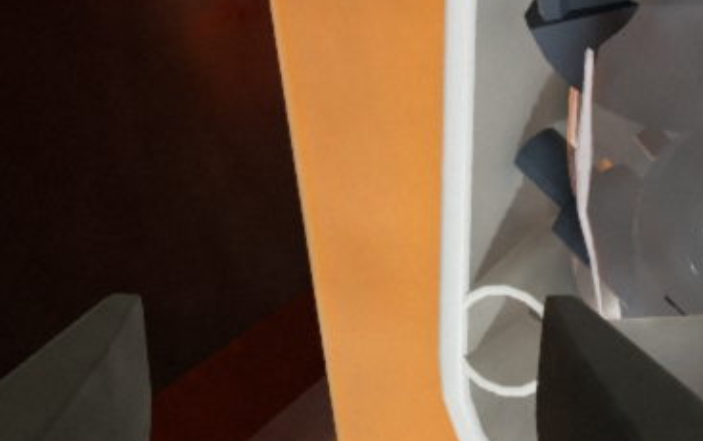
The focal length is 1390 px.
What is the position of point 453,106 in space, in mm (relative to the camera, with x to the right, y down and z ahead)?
(18, -20, 240)

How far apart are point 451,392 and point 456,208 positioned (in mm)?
36

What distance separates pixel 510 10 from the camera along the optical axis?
0.813 feet

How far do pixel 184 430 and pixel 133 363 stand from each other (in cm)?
31.8

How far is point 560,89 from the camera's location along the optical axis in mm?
272

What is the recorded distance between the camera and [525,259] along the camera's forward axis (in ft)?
0.845

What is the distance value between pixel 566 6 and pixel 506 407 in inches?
3.14

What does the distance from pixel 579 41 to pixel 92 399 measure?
15.0 centimetres

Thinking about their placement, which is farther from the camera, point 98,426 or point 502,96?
point 502,96

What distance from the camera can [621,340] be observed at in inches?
4.41

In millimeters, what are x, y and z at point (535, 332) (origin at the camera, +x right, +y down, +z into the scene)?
(36, 22, 274)

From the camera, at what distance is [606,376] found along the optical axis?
0.103 metres

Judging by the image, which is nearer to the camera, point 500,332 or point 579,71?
point 579,71

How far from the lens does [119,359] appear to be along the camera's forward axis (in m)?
0.115

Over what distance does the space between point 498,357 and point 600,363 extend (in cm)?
15.7

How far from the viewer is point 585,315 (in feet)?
0.391

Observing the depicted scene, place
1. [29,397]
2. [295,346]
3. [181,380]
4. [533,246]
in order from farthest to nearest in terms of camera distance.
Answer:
[295,346], [181,380], [533,246], [29,397]

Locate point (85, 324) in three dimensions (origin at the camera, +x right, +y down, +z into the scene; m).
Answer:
(-0.022, 0.009, 0.116)

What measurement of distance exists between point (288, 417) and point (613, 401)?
1.288 ft

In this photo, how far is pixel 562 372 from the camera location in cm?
11.7

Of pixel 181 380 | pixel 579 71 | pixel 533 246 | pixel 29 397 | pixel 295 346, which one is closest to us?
pixel 29 397

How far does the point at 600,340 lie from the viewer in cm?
11.2
